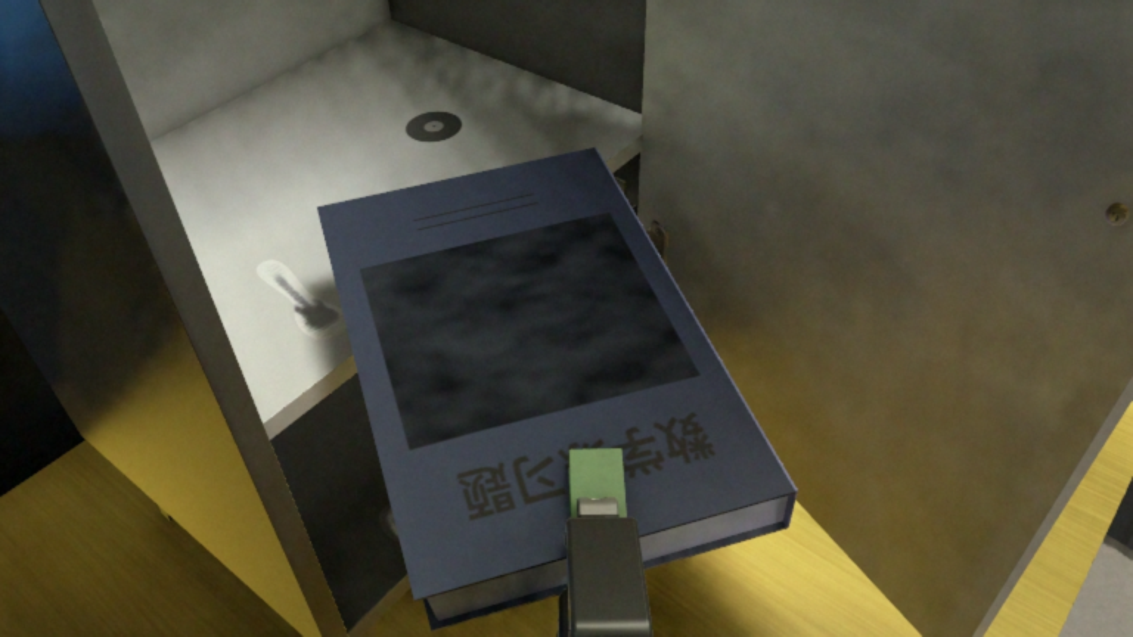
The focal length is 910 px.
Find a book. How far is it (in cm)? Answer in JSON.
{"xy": [474, 364], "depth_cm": 43.5}
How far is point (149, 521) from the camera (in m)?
0.82
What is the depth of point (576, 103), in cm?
69.2
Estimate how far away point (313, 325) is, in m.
0.52
